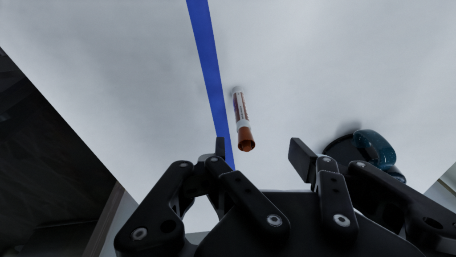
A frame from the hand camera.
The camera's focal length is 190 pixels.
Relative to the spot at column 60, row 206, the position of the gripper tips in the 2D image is higher.
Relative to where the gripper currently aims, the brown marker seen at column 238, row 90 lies 0.2 in left and 1.2 in up.
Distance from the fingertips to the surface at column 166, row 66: 6.8 in.
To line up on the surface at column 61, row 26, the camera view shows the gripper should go up.
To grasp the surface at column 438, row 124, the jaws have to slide right.
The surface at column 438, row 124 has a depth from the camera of 13.8 in.
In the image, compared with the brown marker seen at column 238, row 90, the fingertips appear lower.
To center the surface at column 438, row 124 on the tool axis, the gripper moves 14.7 in right and 1.6 in down.
